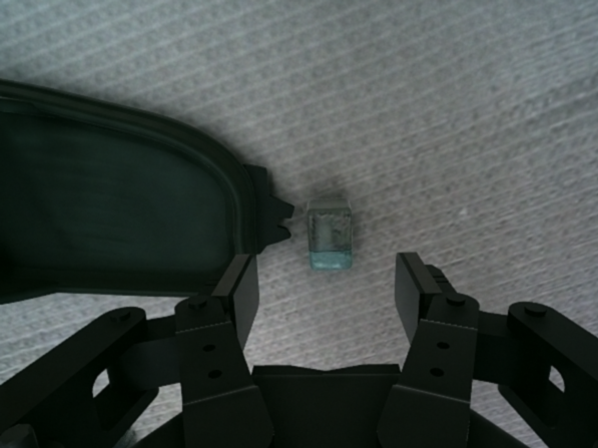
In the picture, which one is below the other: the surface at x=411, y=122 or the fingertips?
The fingertips.

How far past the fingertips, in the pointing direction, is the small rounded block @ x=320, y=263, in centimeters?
~6.4 cm.

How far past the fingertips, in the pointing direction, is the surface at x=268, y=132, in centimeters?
~8.5 cm.

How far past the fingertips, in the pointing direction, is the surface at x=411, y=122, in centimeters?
~8.5 cm.

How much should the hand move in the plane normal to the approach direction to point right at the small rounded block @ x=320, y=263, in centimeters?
Left 0.3 cm; down 1.9 cm.

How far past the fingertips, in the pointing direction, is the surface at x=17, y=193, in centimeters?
~6.9 cm.

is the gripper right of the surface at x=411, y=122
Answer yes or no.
No.

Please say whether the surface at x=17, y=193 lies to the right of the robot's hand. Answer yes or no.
No.

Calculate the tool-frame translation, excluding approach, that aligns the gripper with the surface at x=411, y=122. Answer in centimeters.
Right 4.5 cm; up 5.2 cm.

